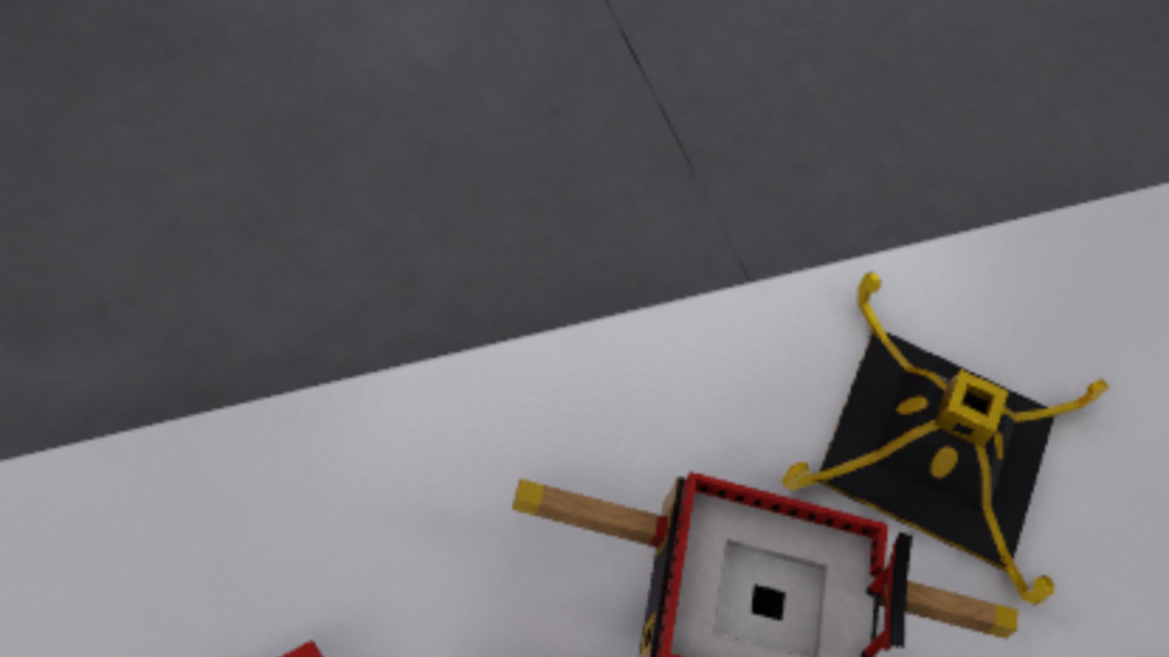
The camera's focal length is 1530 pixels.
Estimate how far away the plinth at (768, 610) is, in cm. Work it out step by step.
Physical span ~ 13.3 cm
Opposite edges: (651, 581), (904, 644)
Apparent span = sqrt((904 - 651)**2 + (644 - 581)**2) = 261 px
Distance = focal length * physical span / apparent span = 1530 * 13.3 / 261 = 78.0 cm
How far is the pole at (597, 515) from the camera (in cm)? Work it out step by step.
Physical span ~ 8.3 cm
Opposite edges: (515, 494), (667, 534)
Apparent span = sqrt((667 - 515)**2 + (534 - 494)**2) = 157 px
Distance = focal length * physical span / apparent span = 1530 * 8.3 / 157 = 80.9 cm
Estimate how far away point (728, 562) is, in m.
0.804
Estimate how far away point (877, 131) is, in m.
2.208
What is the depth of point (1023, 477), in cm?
95.3
